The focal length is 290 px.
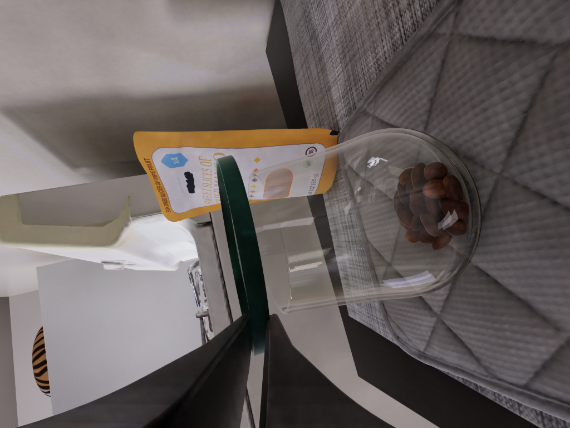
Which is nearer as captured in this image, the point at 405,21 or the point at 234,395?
the point at 234,395

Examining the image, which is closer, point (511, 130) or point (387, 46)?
point (511, 130)

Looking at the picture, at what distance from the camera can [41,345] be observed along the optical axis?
1.215 meters

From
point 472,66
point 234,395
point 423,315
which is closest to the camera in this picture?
point 234,395

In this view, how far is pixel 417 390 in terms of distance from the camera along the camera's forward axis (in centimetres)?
25.6

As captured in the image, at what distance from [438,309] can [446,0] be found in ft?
0.582

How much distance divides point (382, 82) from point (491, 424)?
0.772ft

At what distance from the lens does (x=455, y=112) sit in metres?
0.150

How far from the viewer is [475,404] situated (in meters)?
0.195

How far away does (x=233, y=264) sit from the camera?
0.588 feet

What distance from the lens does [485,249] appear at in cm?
14.9

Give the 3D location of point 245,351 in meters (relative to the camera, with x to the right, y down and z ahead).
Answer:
(-0.013, 0.044, 0.093)

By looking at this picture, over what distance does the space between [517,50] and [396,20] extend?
0.318ft

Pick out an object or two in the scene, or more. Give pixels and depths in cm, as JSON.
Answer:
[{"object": "green round plastic lid", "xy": [242, 237], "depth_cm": 9.4}, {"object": "clear glass", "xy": [347, 216], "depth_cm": 11.4}]

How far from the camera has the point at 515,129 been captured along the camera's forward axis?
0.412 ft

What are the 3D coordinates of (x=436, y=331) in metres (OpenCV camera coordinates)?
(0.103, 0.080, 0.198)

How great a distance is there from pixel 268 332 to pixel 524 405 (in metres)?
0.171

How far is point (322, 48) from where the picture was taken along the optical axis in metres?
0.292
